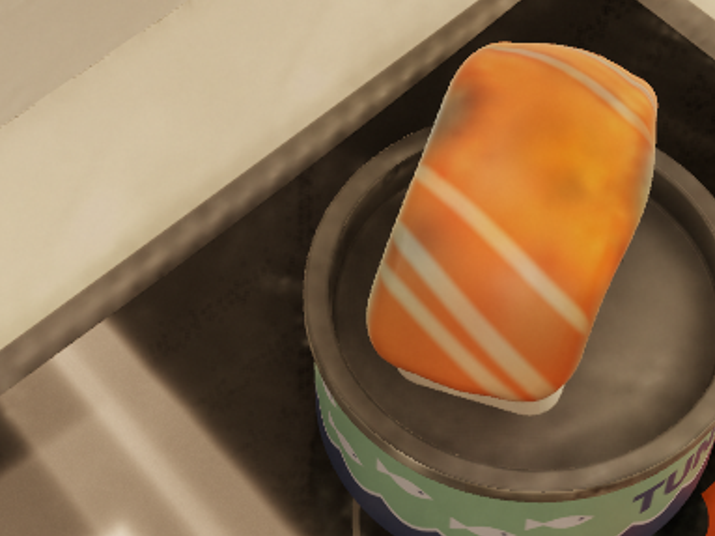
Depth comparison between pixel (624, 75) and pixel (238, 141): which is farther?
pixel (238, 141)
how far between pixel (443, 109) and pixel (544, 327)
Use centimetres. Digits only.
3.5
Say the depth of pixel (443, 109). Use centimetres. Digits only.
29.0
Pixel (77, 90) and pixel (238, 141): distance, in centimetres? Digits only.
3.0
